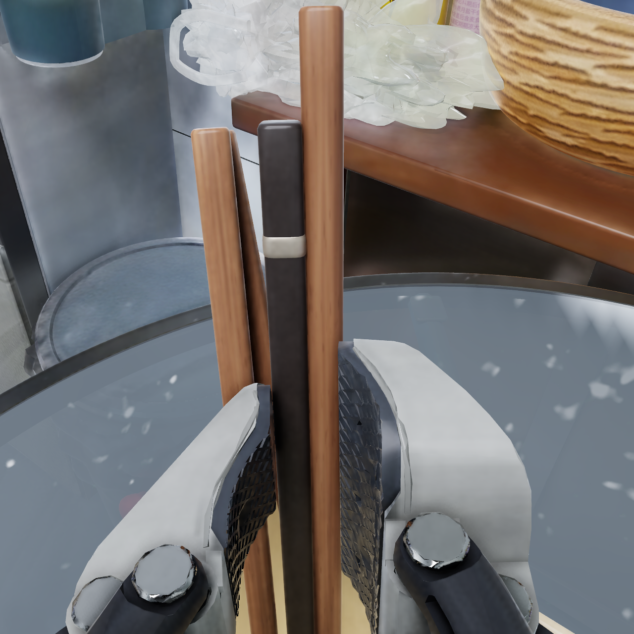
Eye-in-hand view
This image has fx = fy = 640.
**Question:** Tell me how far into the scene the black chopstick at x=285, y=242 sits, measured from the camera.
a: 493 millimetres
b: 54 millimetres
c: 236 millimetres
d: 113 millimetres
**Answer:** d

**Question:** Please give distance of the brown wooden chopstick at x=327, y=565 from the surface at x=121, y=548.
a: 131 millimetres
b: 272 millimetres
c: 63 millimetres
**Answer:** c

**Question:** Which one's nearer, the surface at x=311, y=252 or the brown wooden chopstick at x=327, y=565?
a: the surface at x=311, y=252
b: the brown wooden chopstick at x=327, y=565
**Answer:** a

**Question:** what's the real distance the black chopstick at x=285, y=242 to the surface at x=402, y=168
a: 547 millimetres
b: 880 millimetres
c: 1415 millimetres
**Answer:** a

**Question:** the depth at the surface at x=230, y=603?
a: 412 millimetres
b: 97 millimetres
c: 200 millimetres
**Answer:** b

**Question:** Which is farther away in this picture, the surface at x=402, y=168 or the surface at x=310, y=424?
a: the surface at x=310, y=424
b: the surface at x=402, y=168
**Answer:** b

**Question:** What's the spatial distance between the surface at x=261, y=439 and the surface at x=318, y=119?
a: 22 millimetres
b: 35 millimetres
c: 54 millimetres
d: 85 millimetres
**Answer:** c

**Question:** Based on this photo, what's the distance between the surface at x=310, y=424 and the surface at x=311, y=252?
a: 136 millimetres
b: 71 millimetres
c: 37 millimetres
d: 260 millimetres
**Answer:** c

